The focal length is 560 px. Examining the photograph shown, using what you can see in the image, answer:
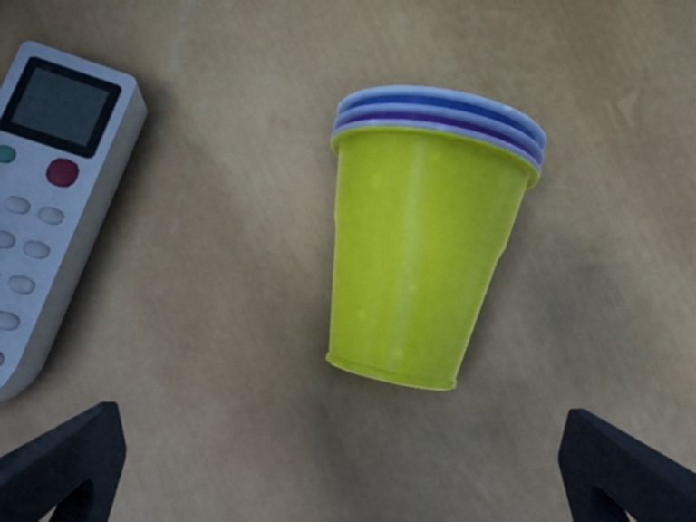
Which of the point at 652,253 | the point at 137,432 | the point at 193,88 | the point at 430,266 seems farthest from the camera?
the point at 652,253

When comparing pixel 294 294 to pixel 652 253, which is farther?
pixel 652 253

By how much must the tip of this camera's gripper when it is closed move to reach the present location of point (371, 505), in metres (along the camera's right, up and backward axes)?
(0.010, -0.057, -0.094)

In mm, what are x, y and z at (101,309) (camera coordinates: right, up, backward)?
(-90, -18, -205)

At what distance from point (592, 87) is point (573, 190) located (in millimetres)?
53

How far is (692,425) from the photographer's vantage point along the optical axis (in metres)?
0.239

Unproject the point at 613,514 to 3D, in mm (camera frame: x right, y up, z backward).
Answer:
(48, -46, -101)

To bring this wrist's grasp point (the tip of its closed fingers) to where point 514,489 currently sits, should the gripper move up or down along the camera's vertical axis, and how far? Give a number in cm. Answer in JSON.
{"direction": "down", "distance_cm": 5.6}

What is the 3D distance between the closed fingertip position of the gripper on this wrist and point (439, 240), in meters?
0.075

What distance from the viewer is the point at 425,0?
252 mm

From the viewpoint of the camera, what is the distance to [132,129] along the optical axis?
0.209 metres

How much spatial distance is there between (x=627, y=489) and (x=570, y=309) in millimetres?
158

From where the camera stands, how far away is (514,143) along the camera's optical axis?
0.174m

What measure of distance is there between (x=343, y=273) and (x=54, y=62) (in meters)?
0.124

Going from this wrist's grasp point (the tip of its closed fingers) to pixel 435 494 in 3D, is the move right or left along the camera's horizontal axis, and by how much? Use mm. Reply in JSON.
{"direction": "right", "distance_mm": 34}

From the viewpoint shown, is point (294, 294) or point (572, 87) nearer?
point (294, 294)

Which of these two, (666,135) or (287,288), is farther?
(666,135)

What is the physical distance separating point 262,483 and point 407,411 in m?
0.060

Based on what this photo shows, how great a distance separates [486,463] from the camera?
22.0cm

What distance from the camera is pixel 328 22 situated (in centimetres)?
24.2

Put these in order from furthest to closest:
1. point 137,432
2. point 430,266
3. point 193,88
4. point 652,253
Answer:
point 652,253
point 193,88
point 137,432
point 430,266

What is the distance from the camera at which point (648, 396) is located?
23.7cm

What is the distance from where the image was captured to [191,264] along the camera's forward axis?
8.39 inches

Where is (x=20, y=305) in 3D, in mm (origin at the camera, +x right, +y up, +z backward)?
(-104, -14, -177)

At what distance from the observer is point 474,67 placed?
25.1 cm

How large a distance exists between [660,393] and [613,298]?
44 millimetres

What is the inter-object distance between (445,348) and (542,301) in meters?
0.079
